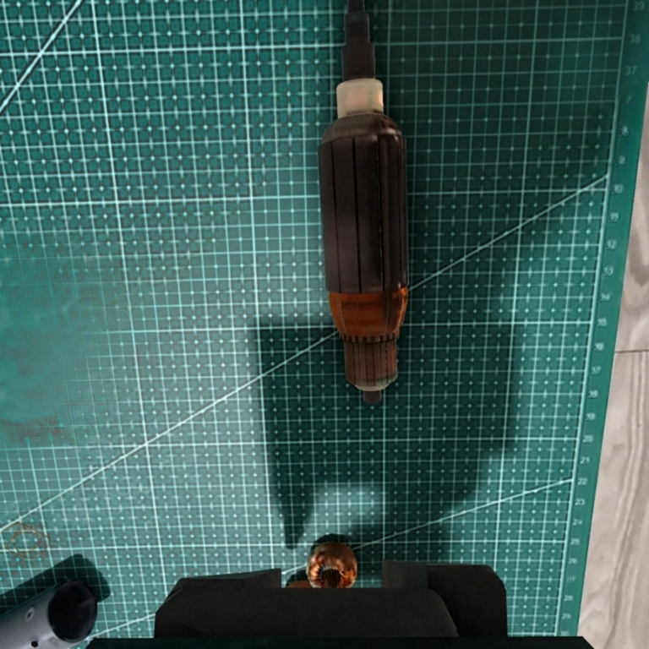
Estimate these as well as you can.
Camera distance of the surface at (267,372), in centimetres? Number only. 18.7
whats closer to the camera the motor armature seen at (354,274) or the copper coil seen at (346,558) motor armature
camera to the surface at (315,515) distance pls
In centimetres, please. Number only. 20.2
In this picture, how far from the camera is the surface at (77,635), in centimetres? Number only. 19.9
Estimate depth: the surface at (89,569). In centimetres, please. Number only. 20.8
